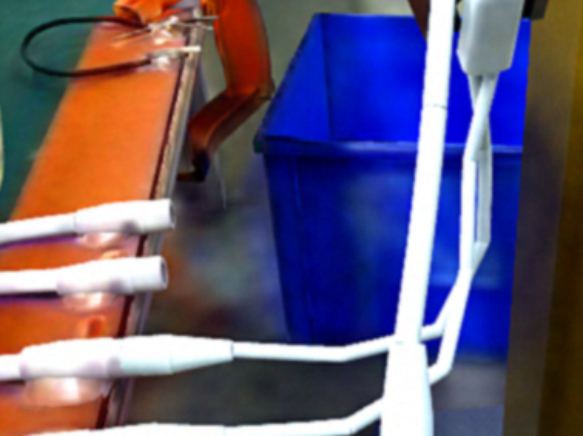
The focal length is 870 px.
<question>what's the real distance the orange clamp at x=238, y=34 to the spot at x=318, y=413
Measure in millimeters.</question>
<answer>Around 794 millimeters.</answer>
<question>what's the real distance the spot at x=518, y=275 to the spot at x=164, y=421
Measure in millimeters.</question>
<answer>Around 651 millimeters.</answer>
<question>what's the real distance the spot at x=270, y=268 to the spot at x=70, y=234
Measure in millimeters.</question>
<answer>Around 1158 millimeters.</answer>
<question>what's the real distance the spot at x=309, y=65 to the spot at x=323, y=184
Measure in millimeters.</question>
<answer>Around 285 millimeters.</answer>
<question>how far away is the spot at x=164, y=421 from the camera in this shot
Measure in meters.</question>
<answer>Around 1.259 meters.</answer>
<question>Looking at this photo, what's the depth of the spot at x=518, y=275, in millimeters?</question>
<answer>Around 788 millimeters.</answer>
